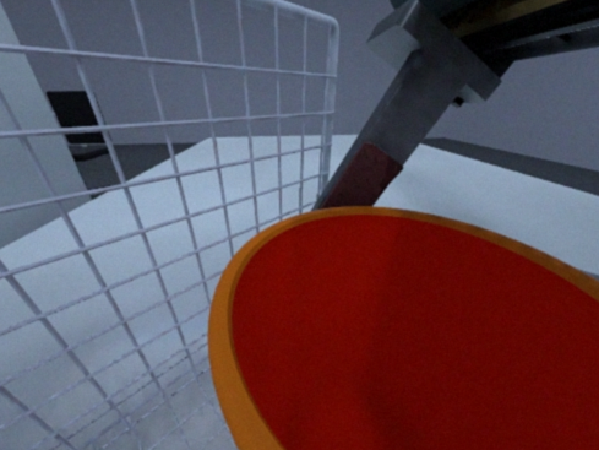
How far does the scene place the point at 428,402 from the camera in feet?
0.261

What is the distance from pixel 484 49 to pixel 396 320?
0.087m

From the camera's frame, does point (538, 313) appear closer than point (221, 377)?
No

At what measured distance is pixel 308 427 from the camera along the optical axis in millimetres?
87

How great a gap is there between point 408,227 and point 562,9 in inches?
2.16

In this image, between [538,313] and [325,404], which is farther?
[325,404]

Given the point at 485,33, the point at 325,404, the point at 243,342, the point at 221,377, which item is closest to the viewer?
the point at 221,377

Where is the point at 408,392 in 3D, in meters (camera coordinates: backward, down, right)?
(-0.086, 0.064, 0.040)

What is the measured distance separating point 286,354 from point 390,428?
52 millimetres

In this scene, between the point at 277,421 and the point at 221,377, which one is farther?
the point at 277,421

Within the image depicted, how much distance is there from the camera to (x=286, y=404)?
0.269 ft

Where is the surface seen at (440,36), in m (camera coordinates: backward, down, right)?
(-0.066, -0.050, 0.037)

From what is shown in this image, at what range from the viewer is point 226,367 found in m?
0.028

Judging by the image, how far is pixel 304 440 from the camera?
83 millimetres

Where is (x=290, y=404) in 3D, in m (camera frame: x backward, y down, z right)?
(-0.085, 0.070, -0.004)

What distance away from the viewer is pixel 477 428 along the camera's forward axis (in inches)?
2.45

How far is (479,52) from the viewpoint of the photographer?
0.071 meters

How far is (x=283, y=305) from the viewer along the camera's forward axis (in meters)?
0.071

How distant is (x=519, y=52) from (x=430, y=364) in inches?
3.72

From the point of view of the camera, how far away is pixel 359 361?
0.314 ft

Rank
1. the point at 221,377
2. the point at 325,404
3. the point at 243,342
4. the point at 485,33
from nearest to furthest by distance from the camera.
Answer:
the point at 221,377, the point at 243,342, the point at 485,33, the point at 325,404

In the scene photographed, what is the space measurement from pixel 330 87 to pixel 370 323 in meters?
0.097

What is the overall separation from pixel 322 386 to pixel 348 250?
65 millimetres
